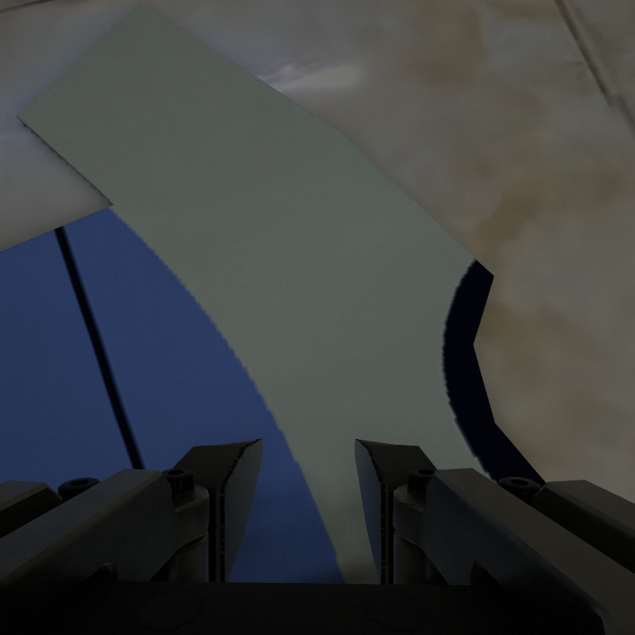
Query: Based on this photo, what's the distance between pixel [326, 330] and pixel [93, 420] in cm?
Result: 10.4
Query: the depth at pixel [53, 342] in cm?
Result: 20.3
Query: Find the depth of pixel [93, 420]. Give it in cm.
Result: 19.3
